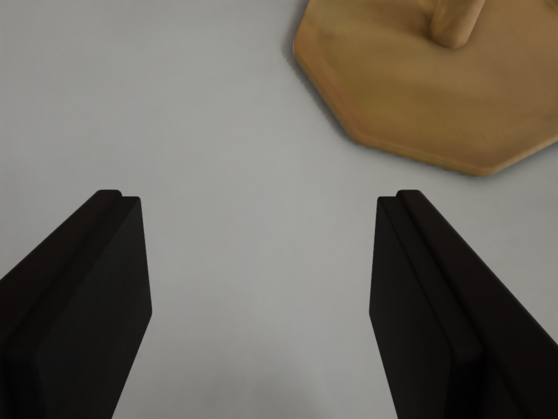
| the spot at [200, 339] or the spot at [512, 178] farther away | spot at [512, 178] |
| the spot at [442, 237] or the spot at [108, 114] farther away | spot at [108, 114] |
| the spot at [387, 91] depth (m) | 0.27 |
